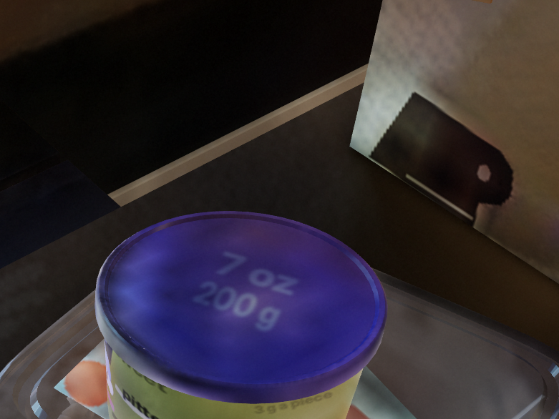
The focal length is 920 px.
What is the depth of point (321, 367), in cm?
28.7
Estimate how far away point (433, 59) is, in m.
0.48
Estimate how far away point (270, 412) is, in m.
0.29
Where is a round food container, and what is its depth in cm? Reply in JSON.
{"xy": [301, 328], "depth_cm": 29.7}
